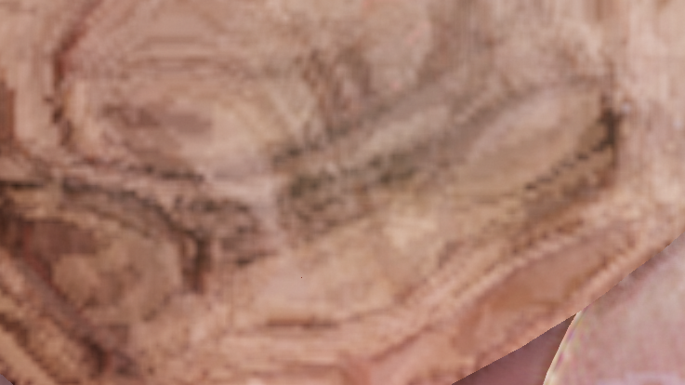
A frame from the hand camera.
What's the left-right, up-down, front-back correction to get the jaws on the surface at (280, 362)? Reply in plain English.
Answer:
Estimate: 0.4 in to the left, 1.4 in down and 1.2 in forward.
